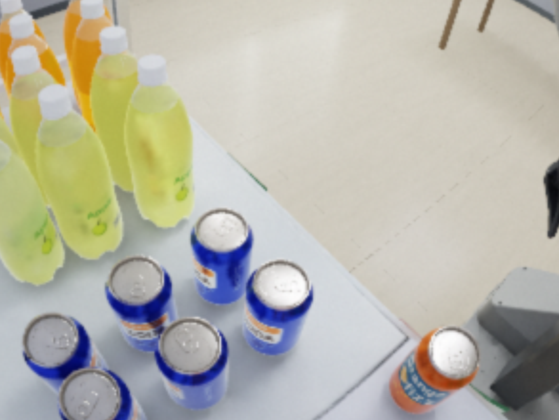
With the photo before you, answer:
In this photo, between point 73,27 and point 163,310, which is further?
point 73,27

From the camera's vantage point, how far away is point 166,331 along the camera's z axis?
391 millimetres

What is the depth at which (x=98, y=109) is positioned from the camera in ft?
1.677

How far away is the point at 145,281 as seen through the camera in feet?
1.380

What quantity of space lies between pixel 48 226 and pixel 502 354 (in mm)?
1330

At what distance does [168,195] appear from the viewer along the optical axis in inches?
21.21

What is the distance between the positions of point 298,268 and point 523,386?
1028 mm

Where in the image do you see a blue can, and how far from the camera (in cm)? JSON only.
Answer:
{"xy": [103, 394], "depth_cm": 34.7}

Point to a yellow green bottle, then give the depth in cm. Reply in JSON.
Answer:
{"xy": [145, 130], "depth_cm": 46.4}

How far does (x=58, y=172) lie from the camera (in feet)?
1.390

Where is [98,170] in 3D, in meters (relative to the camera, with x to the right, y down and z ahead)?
(-0.188, -0.038, 0.454)

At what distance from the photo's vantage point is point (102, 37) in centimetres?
45.8

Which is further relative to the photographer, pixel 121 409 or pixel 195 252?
pixel 195 252

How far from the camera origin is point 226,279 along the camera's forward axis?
0.482 metres

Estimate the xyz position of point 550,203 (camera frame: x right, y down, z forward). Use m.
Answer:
(0.294, 0.000, 0.444)

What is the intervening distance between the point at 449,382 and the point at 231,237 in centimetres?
25.4

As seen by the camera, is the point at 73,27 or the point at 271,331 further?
the point at 73,27

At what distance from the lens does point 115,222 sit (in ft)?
1.730

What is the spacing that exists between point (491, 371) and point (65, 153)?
1316 millimetres
